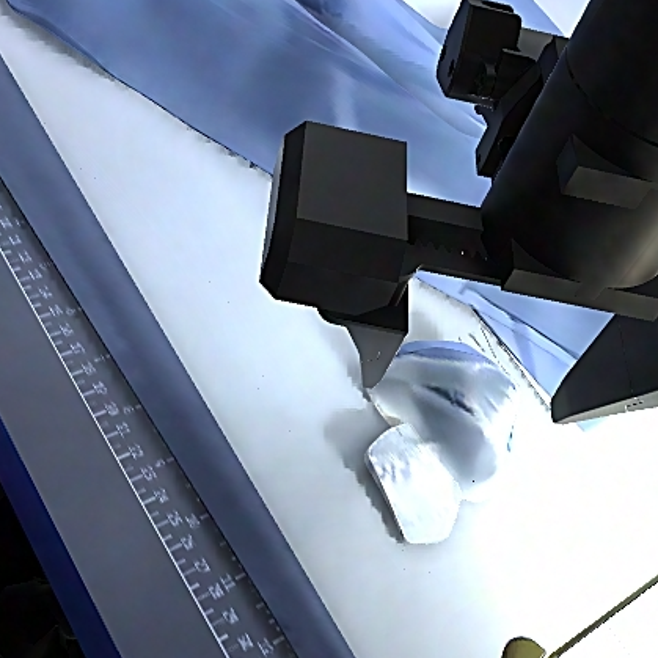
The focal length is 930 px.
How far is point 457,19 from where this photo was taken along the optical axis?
1.026 feet

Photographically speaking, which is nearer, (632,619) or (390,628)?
(390,628)

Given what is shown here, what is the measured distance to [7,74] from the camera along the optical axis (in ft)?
1.434

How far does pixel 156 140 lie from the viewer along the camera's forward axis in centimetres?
44.6

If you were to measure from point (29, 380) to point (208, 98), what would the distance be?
18.4cm

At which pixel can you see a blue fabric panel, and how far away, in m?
(530, 358), 0.436 m

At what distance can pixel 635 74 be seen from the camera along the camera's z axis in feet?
0.736

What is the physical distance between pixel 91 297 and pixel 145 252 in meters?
0.037

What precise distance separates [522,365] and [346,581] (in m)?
0.142

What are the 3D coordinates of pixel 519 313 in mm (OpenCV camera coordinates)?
(89, -8, 444)

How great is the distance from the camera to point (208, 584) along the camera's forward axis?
0.328 meters

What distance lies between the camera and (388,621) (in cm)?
34.2

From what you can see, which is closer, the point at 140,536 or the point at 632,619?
the point at 140,536

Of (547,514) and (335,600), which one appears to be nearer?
(335,600)

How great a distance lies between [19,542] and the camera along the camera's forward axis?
2.383ft

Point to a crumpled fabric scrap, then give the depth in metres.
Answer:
[429,465], 0.382 metres

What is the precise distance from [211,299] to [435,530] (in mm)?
134

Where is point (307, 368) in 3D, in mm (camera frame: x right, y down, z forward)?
(-9, 17, 395)

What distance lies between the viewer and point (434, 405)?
39.3cm
